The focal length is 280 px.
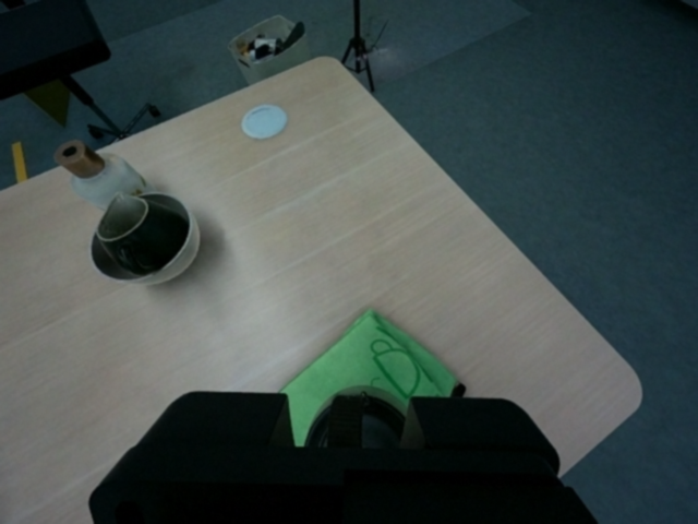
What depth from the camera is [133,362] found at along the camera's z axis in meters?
0.324

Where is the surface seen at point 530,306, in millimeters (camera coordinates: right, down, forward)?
(219, 53, 334)

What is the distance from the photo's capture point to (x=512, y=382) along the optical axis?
0.993 ft

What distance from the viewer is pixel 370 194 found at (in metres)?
0.403

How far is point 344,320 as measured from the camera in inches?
13.18

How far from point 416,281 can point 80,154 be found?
41.3cm

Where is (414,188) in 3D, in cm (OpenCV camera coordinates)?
(9.6, -10.8, 40.5)

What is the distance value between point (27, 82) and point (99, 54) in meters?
0.242

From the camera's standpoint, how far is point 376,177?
415 mm

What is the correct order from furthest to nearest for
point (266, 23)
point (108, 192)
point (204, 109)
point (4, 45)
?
1. point (266, 23)
2. point (4, 45)
3. point (204, 109)
4. point (108, 192)

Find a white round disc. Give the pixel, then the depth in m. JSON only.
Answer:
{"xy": [263, 115], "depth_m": 0.470}

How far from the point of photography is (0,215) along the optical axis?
1.348 feet

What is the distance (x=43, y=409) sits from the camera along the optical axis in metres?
0.308

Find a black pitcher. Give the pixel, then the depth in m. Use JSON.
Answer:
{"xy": [157, 228], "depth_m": 0.303}

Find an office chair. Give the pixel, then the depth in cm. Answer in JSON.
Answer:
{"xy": [43, 48], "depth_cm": 93.9}

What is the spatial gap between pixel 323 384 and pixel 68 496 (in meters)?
0.274

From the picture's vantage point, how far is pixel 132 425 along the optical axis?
0.981 ft

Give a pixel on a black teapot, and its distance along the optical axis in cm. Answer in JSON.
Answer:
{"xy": [348, 426], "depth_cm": 12.7}

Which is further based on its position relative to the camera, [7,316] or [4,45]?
[4,45]

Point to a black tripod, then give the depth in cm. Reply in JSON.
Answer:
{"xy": [357, 46], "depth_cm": 138.9}

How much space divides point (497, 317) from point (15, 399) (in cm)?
56.1

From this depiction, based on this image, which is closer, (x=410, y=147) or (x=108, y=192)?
(x=108, y=192)
